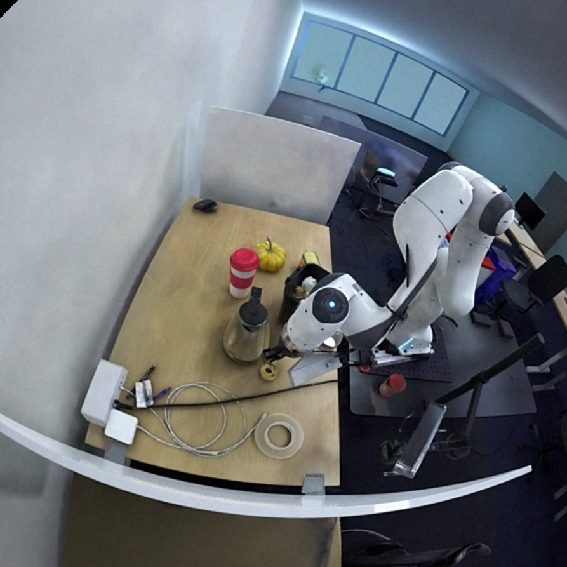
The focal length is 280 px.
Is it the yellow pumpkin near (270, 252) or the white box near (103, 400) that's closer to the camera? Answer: the white box
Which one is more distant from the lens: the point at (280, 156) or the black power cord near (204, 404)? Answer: the point at (280, 156)
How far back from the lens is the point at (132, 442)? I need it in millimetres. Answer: 587 mm
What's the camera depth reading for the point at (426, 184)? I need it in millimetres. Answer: 472 mm
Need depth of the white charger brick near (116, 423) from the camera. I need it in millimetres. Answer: 586 mm
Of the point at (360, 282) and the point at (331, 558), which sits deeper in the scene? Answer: the point at (360, 282)
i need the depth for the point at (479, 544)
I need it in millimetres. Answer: 323 mm
